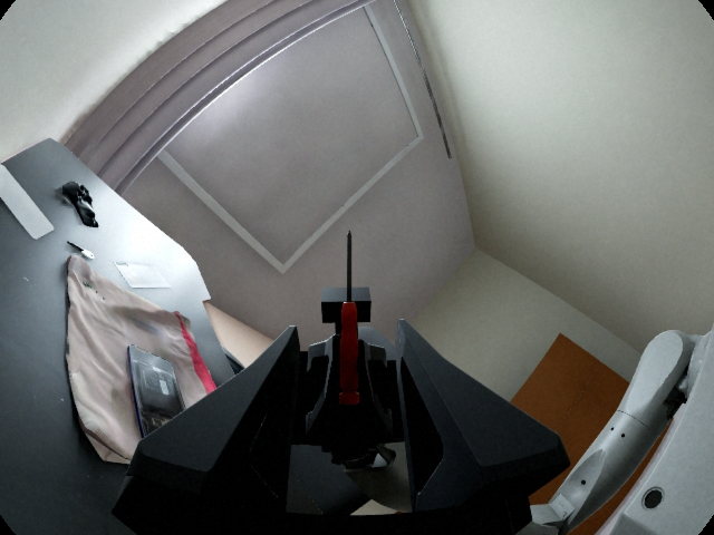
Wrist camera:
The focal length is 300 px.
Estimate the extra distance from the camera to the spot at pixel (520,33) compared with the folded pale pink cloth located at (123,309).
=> Roughly 69.8 centimeters farther from the camera.
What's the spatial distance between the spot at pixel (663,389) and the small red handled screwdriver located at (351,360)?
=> 58.0 centimeters
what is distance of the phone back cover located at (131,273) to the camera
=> I'd estimate 44.1 centimeters.
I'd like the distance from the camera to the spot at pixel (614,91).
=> Roughly 87.5 centimeters from the viewpoint.
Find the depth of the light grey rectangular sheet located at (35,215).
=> About 24.9 centimeters.
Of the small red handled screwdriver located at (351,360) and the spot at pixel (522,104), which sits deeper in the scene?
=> The spot at pixel (522,104), it's more distant.
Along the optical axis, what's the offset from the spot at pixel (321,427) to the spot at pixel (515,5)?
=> Close to 75.1 centimeters.
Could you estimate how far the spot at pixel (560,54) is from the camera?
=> It's about 96.2 centimeters away.
